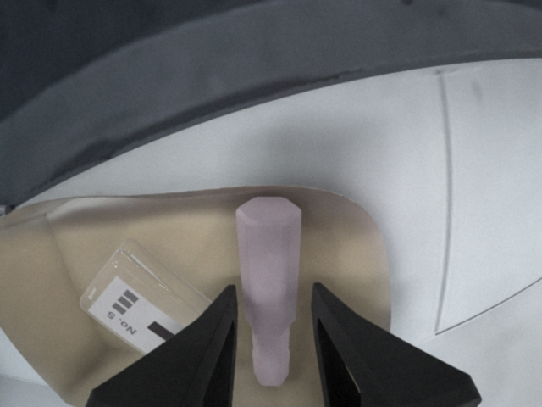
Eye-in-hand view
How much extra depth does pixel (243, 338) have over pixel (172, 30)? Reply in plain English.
Depth difference is 5.6 centimetres.
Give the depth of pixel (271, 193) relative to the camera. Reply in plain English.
That's 10.4 centimetres.
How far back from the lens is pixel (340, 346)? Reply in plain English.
Roughly 7.0 centimetres from the viewpoint.
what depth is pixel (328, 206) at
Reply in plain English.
Roughly 10.5 centimetres from the viewpoint.
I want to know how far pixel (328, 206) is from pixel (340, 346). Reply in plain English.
roughly 5.2 centimetres
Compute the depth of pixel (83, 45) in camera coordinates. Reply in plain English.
The camera is 8.1 centimetres from pixel (83, 45).
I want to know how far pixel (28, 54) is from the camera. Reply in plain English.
Around 7.8 centimetres.
